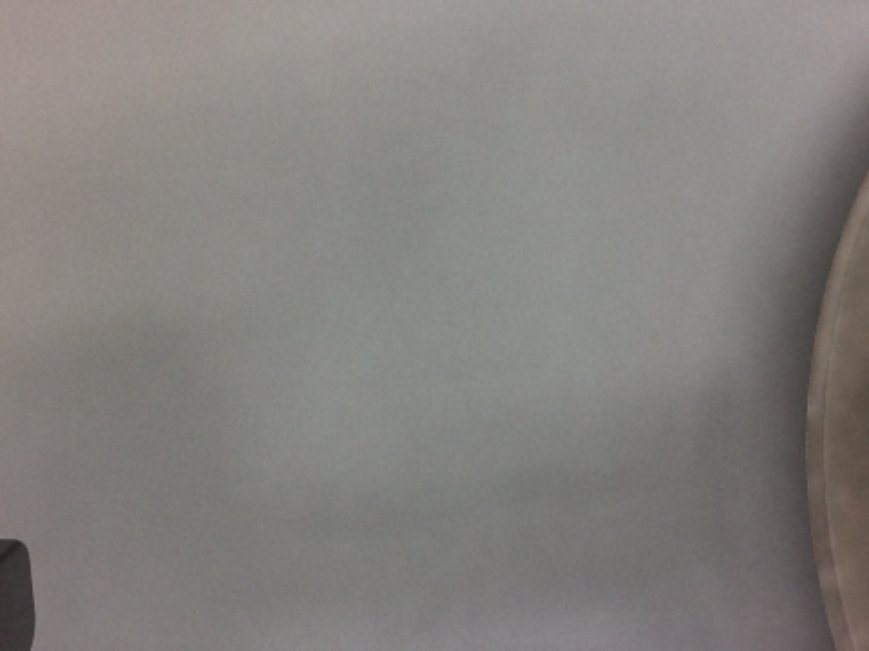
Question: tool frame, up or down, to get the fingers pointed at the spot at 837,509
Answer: down

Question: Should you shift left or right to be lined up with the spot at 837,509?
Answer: right

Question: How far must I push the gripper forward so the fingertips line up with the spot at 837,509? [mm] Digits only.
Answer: 72

